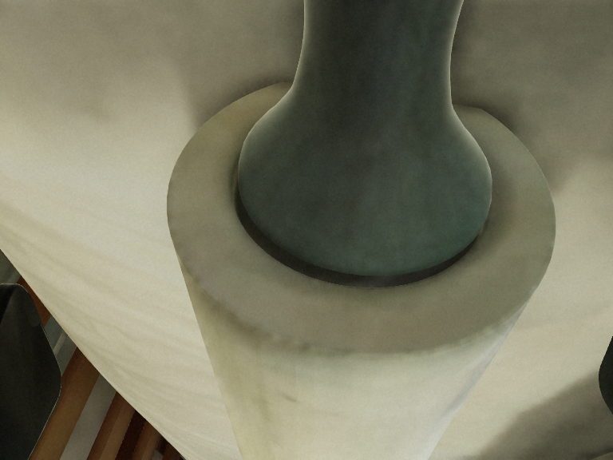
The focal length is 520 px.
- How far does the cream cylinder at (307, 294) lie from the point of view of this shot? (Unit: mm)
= 71
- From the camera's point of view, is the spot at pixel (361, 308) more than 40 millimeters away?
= yes
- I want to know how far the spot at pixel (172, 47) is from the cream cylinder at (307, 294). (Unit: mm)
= 60
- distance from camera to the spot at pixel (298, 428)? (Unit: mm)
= 90
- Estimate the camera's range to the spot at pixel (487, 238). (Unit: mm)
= 77
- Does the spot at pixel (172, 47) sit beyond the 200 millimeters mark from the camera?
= no
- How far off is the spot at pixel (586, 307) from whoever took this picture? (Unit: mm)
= 139
